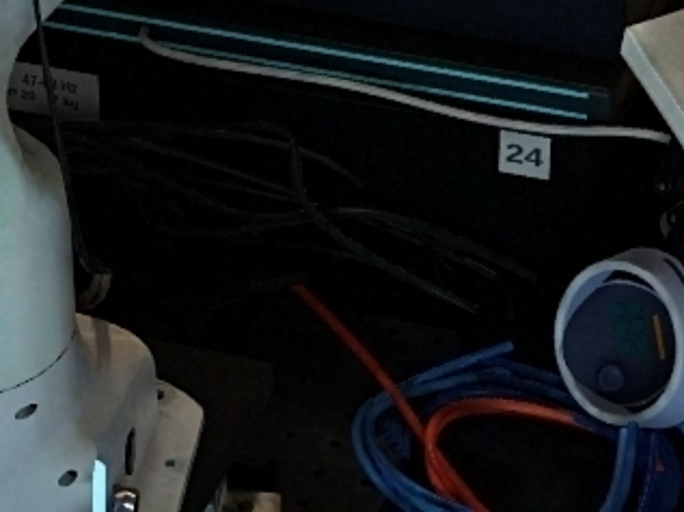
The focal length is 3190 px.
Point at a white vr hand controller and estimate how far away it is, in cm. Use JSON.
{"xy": [616, 364], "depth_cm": 171.1}
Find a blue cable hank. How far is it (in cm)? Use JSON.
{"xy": [503, 348], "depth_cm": 174.3}
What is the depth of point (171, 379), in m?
1.624
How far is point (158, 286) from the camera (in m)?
1.787
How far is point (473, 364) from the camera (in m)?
1.745
